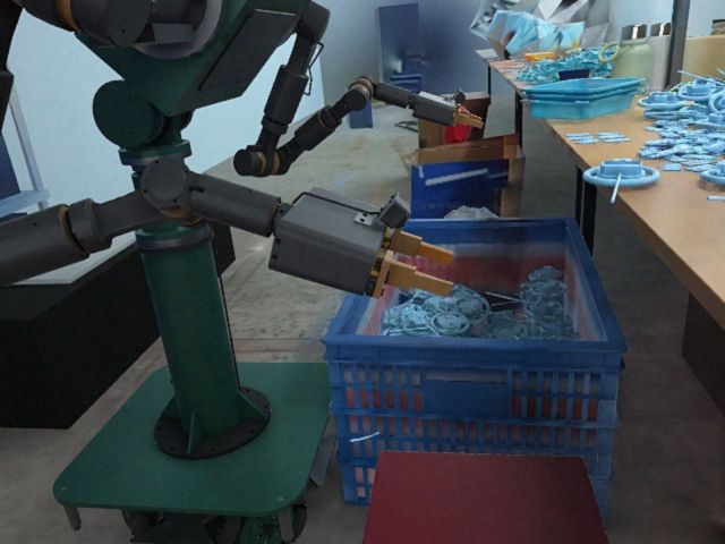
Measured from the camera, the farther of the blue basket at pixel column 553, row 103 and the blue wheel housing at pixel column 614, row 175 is the blue basket.
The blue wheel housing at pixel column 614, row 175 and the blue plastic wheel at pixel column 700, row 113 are 61 cm apart.
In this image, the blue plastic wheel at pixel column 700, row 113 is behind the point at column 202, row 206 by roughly 73 cm.
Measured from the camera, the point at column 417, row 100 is 128 cm away.
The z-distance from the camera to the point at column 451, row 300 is 162 cm.
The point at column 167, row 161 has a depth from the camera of 56 cm.
